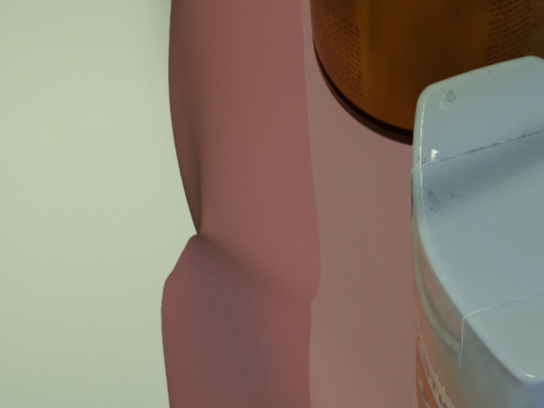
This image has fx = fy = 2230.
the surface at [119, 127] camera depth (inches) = 17.3
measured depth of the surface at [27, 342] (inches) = 16.7
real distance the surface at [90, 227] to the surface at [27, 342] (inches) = 1.0
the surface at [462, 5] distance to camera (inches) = 14.6
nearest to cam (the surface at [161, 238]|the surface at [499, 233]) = surface at [499, 233]
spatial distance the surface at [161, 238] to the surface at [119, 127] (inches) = 1.0
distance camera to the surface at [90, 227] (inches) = 17.0
